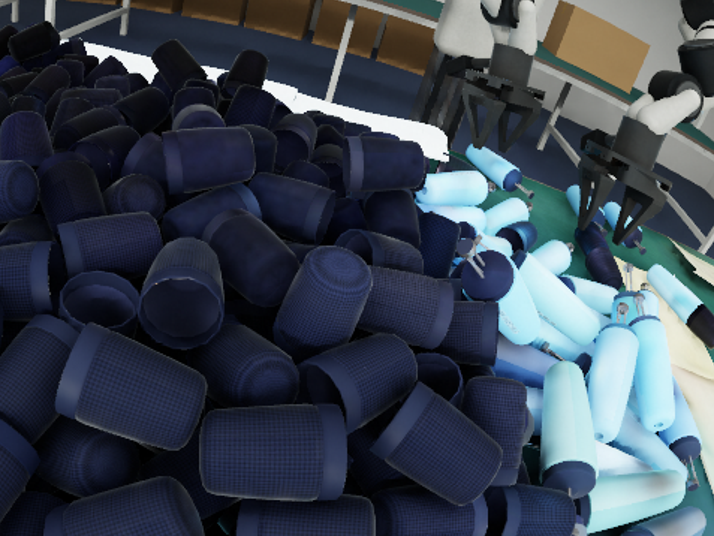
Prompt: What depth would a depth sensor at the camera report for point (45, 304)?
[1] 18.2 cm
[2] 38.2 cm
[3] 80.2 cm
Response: 1

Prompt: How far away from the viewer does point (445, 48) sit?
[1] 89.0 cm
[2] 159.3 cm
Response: 1

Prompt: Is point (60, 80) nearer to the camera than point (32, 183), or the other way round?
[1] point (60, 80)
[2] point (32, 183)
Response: 2

